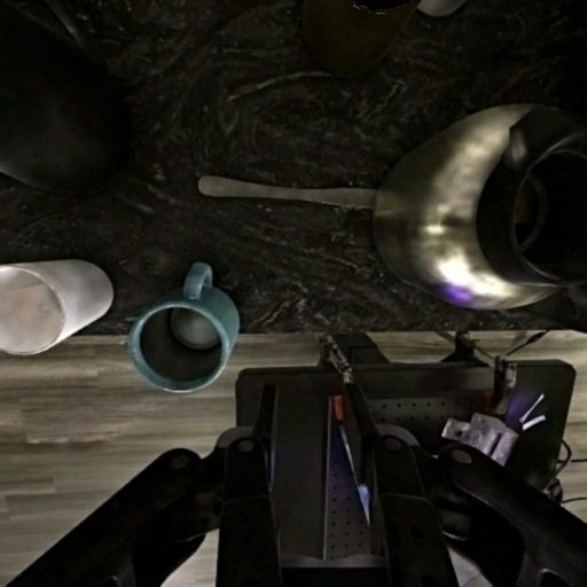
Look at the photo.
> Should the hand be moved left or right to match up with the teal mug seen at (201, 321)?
left
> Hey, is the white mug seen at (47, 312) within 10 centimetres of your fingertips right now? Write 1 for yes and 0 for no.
0
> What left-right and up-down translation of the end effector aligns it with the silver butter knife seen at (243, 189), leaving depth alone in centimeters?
left: 6 centimetres; up: 12 centimetres
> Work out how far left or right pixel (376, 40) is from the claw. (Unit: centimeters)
right: 6 centimetres
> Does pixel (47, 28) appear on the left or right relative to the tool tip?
left
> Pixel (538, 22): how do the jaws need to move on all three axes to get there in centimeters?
right: 24 centimetres; up: 28 centimetres; forward: 22 centimetres
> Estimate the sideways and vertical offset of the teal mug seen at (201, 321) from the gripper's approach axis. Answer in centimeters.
left: 11 centimetres; down: 2 centimetres
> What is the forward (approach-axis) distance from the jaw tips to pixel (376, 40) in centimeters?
around 15 centimetres
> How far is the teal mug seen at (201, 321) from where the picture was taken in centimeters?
around 32 centimetres
